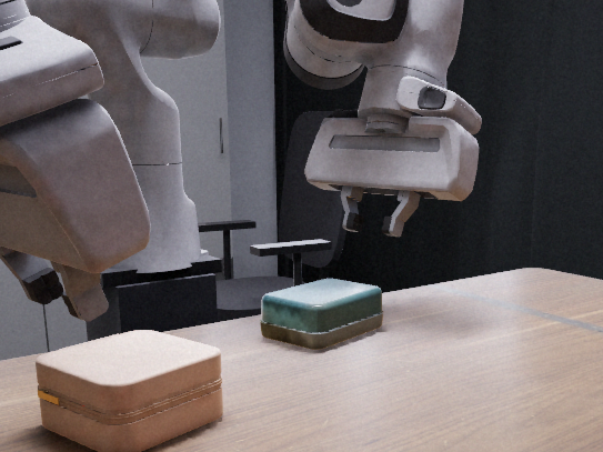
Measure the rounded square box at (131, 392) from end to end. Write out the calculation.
Actual size ≈ 12.3 cm
Edge pixels: (41, 411), (221, 375)
Size in the image = √((221 − 41)² + (411 − 375)²) = 184 px
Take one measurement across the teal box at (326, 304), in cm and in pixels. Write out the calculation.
Actual size ≈ 12.5 cm
Edge pixels: (262, 320), (381, 291)
Size in the image = √((381 − 262)² + (320 − 291)²) = 122 px
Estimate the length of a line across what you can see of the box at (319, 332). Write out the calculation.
Actual size ≈ 11.7 cm
Edge pixels: (264, 336), (378, 328)
Size in the image = √((378 − 264)² + (336 − 328)²) = 114 px
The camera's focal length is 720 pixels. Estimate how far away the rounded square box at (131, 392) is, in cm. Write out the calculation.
Distance from the camera = focal length × actual size / size in the image = 720 × 12.3 / 184 = 48.1 cm
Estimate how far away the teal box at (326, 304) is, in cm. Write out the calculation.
Distance from the camera = focal length × actual size / size in the image = 720 × 12.5 / 122 = 73.8 cm
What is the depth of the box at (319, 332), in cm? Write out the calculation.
Distance from the camera = focal length × actual size / size in the image = 720 × 11.7 / 114 = 73.9 cm
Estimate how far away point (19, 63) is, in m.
0.314
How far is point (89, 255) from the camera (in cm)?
33.7
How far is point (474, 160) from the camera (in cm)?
73.0
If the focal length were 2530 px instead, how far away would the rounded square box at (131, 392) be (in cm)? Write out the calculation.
Distance from the camera = focal length × actual size / size in the image = 2530 × 12.3 / 184 = 169.1 cm
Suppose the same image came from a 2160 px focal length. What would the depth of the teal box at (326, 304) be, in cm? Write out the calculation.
Distance from the camera = focal length × actual size / size in the image = 2160 × 12.5 / 122 = 221.3 cm
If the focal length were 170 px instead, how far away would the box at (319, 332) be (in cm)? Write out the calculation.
Distance from the camera = focal length × actual size / size in the image = 170 × 11.7 / 114 = 17.4 cm
